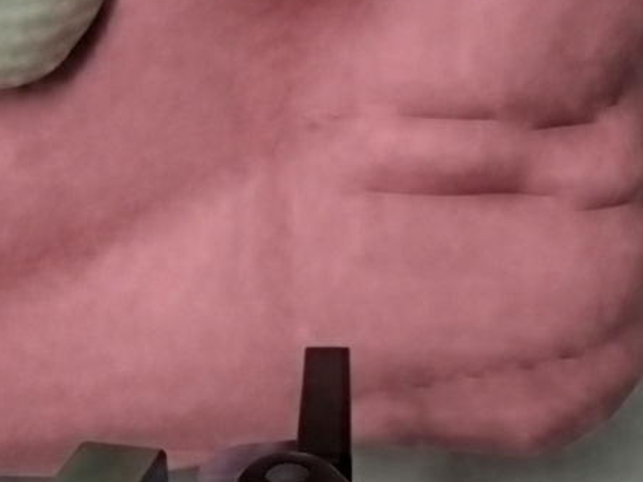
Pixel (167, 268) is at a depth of 19.5 centimetres.
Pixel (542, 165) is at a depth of 18.8 centimetres.
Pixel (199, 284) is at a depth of 19.5 centimetres.
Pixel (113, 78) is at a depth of 18.3 centimetres.
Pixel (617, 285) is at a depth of 19.0 centimetres.
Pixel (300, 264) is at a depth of 19.8 centimetres.
